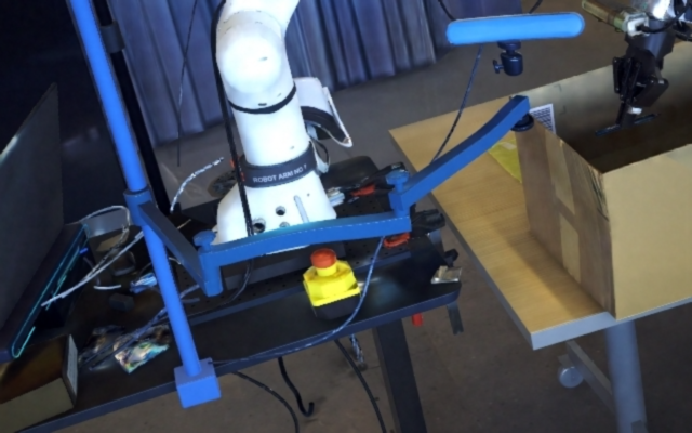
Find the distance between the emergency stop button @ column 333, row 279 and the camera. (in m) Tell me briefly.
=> Roughly 1.93 m from the viewpoint.
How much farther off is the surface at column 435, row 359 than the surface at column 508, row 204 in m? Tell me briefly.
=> 0.90 m more distance.
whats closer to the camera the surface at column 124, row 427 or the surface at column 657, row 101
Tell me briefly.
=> Looks like the surface at column 657, row 101.
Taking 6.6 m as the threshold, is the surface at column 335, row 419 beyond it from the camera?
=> nope
